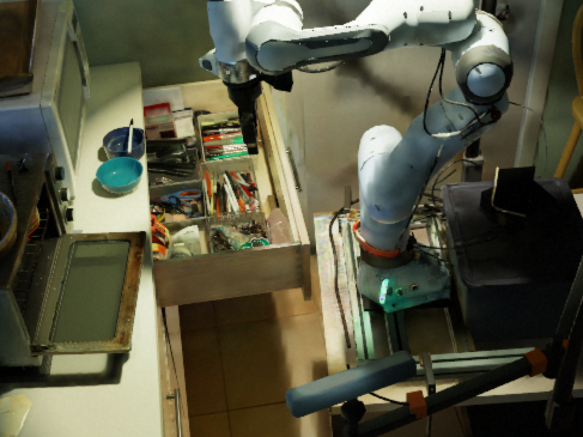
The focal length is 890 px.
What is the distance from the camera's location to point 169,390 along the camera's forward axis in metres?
2.047

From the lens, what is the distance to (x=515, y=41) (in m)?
2.847

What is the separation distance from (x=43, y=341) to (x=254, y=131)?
0.594 m

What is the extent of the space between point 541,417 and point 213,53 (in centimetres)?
144.8

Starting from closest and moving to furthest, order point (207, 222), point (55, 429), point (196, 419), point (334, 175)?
1. point (55, 429)
2. point (207, 222)
3. point (196, 419)
4. point (334, 175)

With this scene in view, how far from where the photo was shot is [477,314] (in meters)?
1.937

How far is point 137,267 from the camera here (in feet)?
6.287

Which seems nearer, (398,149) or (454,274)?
(398,149)

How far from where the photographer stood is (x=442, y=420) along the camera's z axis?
277.5 centimetres

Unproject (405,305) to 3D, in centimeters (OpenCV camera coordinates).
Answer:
(26.0, 20.0, 202.5)

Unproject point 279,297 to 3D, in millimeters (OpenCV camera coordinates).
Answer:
(-43, 285, 3192)

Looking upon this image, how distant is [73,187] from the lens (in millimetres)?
2142

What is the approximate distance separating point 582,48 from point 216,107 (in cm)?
120.7

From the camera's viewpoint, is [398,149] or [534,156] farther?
[534,156]

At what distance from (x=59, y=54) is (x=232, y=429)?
129.4 cm

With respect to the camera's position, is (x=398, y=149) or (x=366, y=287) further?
(x=366, y=287)

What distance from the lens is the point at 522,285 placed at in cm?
185.9

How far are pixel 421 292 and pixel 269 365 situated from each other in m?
1.045

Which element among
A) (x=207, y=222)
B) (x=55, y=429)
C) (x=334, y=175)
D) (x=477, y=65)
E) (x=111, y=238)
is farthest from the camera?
(x=334, y=175)

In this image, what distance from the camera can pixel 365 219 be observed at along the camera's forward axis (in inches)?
76.00

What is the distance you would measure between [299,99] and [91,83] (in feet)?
2.199

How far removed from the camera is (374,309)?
203.0 centimetres

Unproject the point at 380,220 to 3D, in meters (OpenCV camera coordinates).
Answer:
(0.181, 0.005, 1.807)
